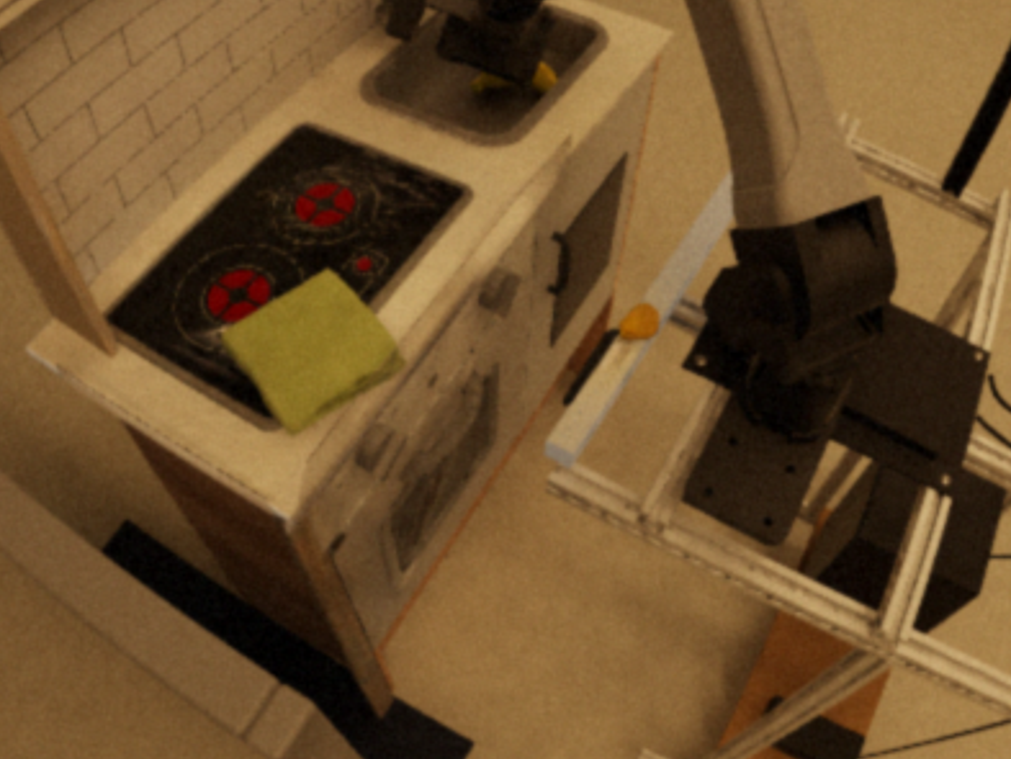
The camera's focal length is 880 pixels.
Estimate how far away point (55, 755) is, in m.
1.05
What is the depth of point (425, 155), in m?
0.76
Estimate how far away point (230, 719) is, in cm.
30.5
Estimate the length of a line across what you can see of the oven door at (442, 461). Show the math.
Actual size: about 33.1 cm
Endpoints: (350, 601), (527, 333)
Size in the image = sqrt((527 - 350)^2 + (601 - 333)^2) = 321 px
